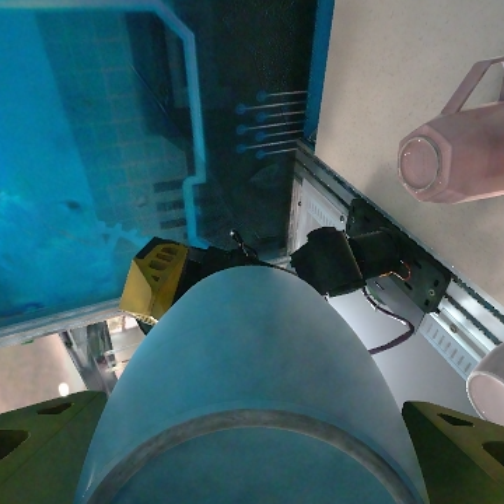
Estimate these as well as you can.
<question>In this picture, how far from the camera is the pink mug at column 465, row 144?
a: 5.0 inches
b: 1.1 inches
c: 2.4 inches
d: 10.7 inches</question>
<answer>d</answer>
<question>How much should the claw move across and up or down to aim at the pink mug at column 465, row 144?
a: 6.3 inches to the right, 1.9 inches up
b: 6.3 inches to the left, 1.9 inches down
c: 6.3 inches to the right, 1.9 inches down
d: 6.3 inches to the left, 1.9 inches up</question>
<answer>a</answer>
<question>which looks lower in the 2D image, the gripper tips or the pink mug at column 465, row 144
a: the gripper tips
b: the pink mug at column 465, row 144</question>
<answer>a</answer>
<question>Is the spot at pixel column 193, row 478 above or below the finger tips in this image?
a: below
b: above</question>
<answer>a</answer>
